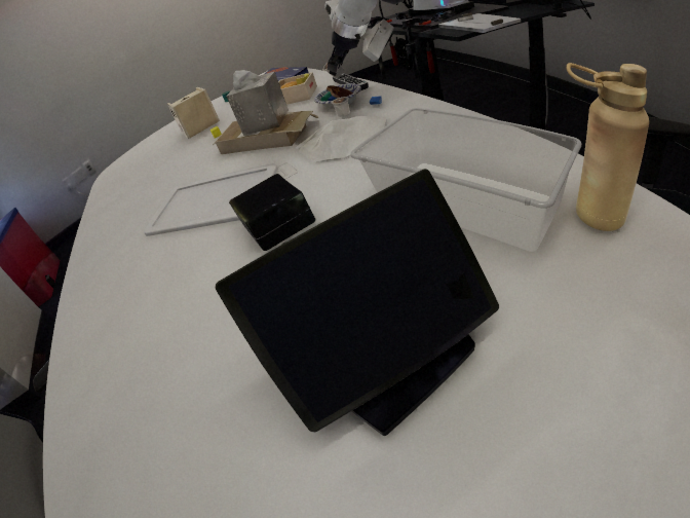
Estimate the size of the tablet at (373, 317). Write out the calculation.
Actual size ≈ 25.7 cm
Endpoints: (269, 376), (477, 259)
Size in pixels = √((477 - 269)² + (376 - 259)²) = 239 px
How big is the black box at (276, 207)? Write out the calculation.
Actual size ≈ 11.6 cm
Endpoints: (245, 227), (302, 193)
Size in pixels = √((302 - 245)² + (227 - 193)²) = 66 px
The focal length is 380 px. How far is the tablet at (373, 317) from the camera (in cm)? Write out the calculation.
Depth = focal length × actual size / size in pixels = 380 × 25.7 / 239 = 40.9 cm
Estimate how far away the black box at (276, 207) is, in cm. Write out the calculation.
Depth = focal length × actual size / size in pixels = 380 × 11.6 / 66 = 66.8 cm
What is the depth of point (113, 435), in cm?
46.0
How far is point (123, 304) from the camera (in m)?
0.674
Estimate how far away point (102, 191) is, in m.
1.192
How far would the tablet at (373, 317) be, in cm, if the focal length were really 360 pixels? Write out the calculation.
Depth = focal length × actual size / size in pixels = 360 × 25.7 / 239 = 38.7 cm
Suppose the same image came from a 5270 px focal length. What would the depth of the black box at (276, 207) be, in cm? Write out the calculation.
Depth = focal length × actual size / size in pixels = 5270 × 11.6 / 66 = 926.2 cm
